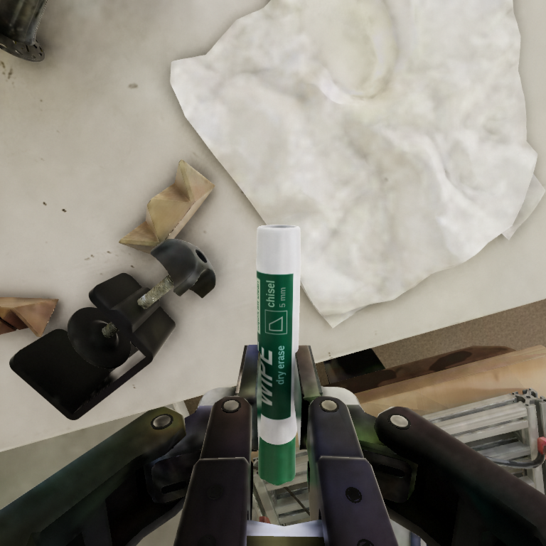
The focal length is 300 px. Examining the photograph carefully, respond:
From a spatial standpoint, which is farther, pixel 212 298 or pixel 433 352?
pixel 433 352

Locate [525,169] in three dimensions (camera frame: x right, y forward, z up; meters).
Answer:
(0.164, 0.192, 0.067)

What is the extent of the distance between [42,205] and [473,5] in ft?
0.96

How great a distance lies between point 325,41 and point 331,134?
53 millimetres

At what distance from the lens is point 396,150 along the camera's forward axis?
6.90 inches

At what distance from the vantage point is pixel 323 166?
0.614 feet

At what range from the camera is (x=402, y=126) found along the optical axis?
0.18 meters

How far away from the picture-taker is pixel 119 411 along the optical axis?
0.23m

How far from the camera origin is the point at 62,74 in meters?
0.18

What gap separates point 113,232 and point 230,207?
82mm

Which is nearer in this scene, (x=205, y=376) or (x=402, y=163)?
(x=402, y=163)

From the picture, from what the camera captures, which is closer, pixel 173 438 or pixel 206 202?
pixel 173 438

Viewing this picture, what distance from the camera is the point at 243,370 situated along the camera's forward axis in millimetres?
109

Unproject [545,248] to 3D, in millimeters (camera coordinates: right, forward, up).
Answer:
(196, 212, 18)

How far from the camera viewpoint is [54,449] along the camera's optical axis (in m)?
0.75

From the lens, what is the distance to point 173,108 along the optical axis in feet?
0.61

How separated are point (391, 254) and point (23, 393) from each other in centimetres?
29.6
